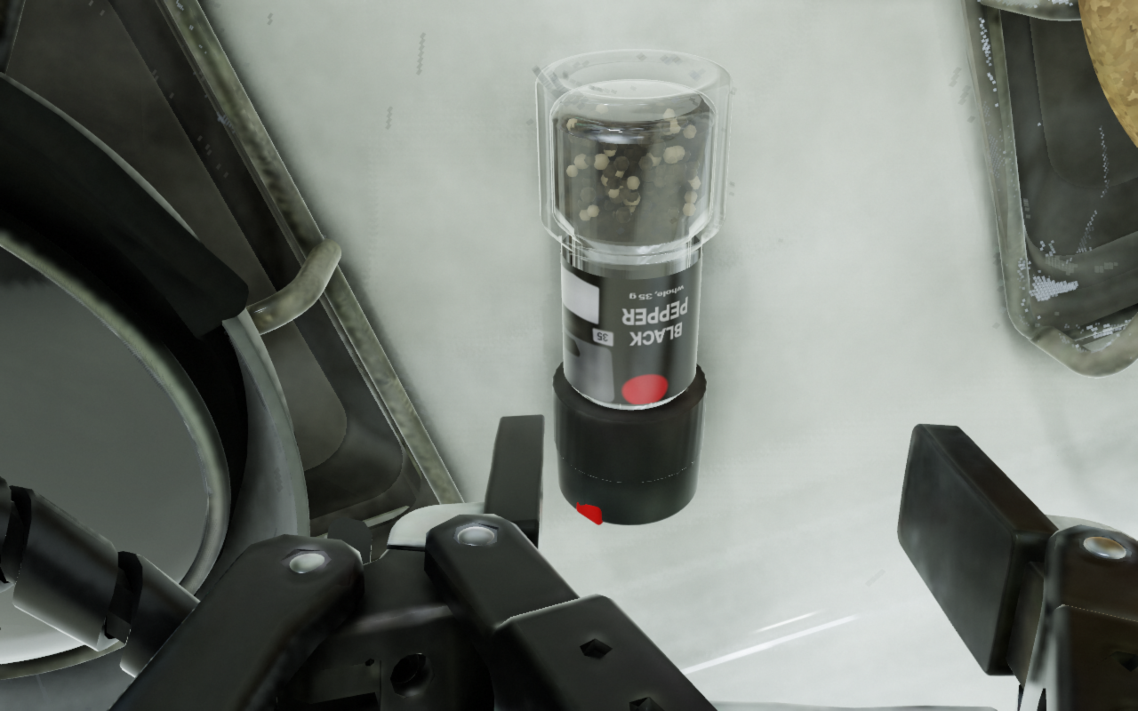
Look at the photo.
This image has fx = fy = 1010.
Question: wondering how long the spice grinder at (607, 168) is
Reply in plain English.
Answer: Roughly 8.7 centimeters.

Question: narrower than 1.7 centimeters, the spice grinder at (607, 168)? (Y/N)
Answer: N

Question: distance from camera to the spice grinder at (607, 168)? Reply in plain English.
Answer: Looks like 21.6 centimeters.

